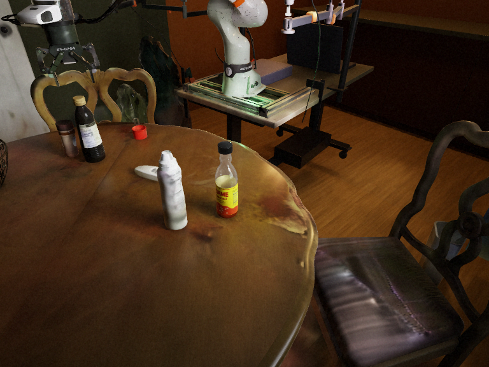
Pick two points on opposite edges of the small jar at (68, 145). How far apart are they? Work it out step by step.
Real size ≈ 9.3 cm
Edge pixels: (66, 130), (71, 157)
Size in pixels = √((71 - 66)² + (157 - 130)²) = 27 px
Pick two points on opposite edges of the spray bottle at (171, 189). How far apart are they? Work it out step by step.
Real size ≈ 5.1 cm
Edge pixels: (160, 191), (182, 188)
Size in pixels = √((182 - 160)² + (191 - 188)²) = 22 px
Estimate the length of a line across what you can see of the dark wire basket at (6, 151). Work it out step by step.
Real size ≈ 11.7 cm
Edge pixels: (4, 141), (4, 181)
Size in pixels = 181 - 141 = 40 px
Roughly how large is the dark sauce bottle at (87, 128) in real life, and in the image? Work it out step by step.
Real size ≈ 18.4 cm
Edge pixels: (82, 105), (96, 162)
Size in pixels = √((96 - 82)² + (162 - 105)²) = 59 px
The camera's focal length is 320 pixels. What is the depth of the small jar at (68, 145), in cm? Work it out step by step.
Distance = focal length × real size / size in pixels = 320 × 9.3 / 27 = 110.2 cm
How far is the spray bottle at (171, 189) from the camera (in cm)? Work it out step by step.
Distance = focal length × real size / size in pixels = 320 × 5.1 / 22 = 74.2 cm
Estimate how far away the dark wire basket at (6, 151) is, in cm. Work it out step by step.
Distance = focal length × real size / size in pixels = 320 × 11.7 / 40 = 93.6 cm
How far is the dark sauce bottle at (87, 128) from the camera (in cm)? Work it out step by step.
Distance = focal length × real size / size in pixels = 320 × 18.4 / 59 = 99.8 cm
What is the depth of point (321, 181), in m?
2.33
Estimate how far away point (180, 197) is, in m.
0.75
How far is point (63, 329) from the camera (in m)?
0.58
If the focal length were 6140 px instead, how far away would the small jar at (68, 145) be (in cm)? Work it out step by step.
Distance = focal length × real size / size in pixels = 6140 × 9.3 / 27 = 2114.9 cm
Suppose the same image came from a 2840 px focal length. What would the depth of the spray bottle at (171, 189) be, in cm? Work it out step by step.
Distance = focal length × real size / size in pixels = 2840 × 5.1 / 22 = 658.4 cm
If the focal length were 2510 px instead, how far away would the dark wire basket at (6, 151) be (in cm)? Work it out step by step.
Distance = focal length × real size / size in pixels = 2510 × 11.7 / 40 = 734.2 cm
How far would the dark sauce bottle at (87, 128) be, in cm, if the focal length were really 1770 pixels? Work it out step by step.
Distance = focal length × real size / size in pixels = 1770 × 18.4 / 59 = 552.0 cm
